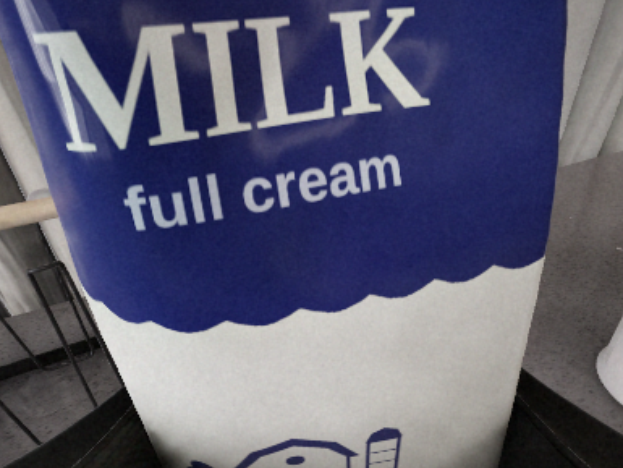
[request] I want to know how far the spot at 8,255 is from the camera. (Unit: cm)
[reply] 41.8
[request] Camera distance of the spot at 65,358? (Unit: cm)
[reply] 38.5
[request] Length of the straight line joining the spot at 298,89 and the spot at 8,255? (Unit: cm)
[reply] 47.7
